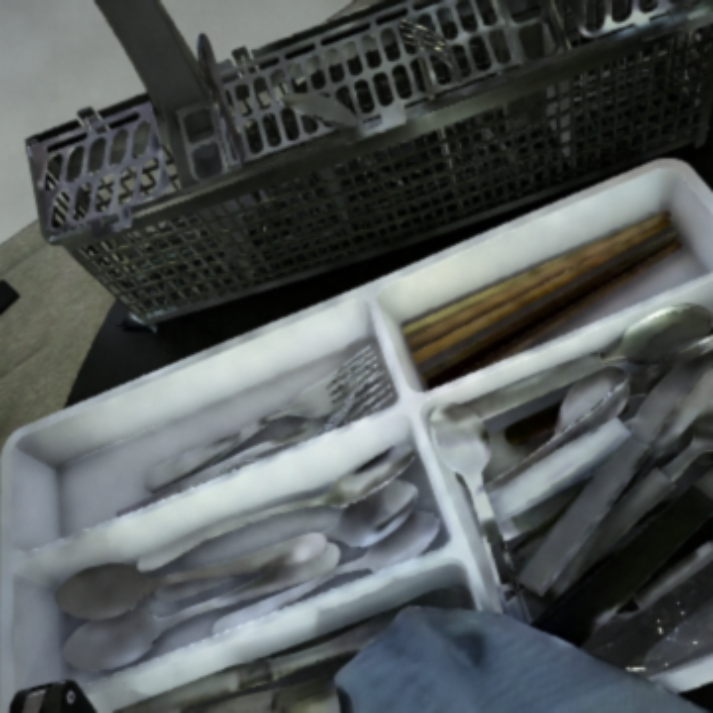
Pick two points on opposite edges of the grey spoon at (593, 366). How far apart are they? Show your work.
True size ≈ 15.0 cm
Edges: (481, 420), (710, 312)
Apparent size = sqrt((710 - 481)^2 + (420 - 312)^2) = 253 px
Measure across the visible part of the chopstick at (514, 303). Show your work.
True size ≈ 19.8 cm
Edges: (414, 359), (670, 219)
Apparent size = sqrt((670 - 414)^2 + (359 - 219)^2) = 292 px
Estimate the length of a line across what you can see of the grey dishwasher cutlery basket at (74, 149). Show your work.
True size ≈ 42.7 cm
Edges: (30, 164), (635, 164)
Apparent size = 635 - 30 = 605 px
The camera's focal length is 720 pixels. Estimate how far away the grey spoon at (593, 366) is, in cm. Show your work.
Distance = focal length * true size / apparent size = 720 * 15.0 / 253 = 42.7 cm
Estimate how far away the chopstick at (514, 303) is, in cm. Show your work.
Distance = focal length * true size / apparent size = 720 * 19.8 / 292 = 48.8 cm
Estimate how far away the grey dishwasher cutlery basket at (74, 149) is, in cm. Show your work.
Distance = focal length * true size / apparent size = 720 * 42.7 / 605 = 50.8 cm
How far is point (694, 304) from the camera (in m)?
0.429
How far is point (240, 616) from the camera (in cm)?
43.6
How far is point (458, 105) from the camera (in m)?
0.440
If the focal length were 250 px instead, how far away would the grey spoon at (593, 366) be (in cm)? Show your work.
Distance = focal length * true size / apparent size = 250 * 15.0 / 253 = 14.8 cm
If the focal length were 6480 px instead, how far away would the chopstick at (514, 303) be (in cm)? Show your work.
Distance = focal length * true size / apparent size = 6480 * 19.8 / 292 = 439.4 cm
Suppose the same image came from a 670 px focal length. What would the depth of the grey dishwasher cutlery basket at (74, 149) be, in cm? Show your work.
Distance = focal length * true size / apparent size = 670 * 42.7 / 605 = 47.3 cm
